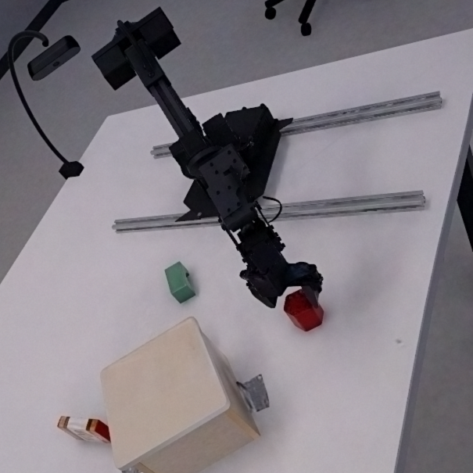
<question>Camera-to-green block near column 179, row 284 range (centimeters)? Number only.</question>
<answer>90.8</answer>
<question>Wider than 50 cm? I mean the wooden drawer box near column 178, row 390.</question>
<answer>No</answer>
